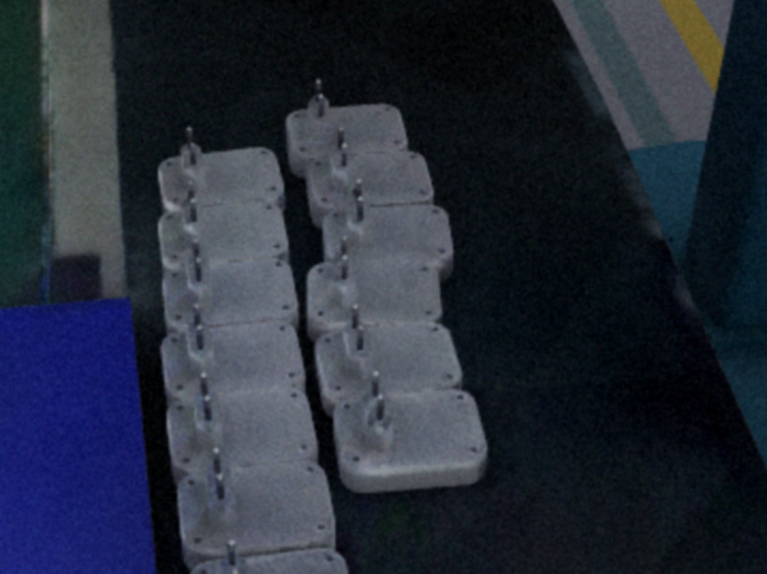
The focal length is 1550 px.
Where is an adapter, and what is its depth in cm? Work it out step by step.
Location: (261, 240)
Opposite edges: (158, 230), (281, 217)
Size in pixels = √((281 - 158)² + (230 - 217)²) = 124 px
True size ≈ 8.4 cm
Depth = focal length · true size / size in pixels = 1550 · 8.4 / 124 = 105.0 cm
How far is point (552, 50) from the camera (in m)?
1.237
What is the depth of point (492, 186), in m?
1.105
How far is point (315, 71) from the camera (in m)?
1.225
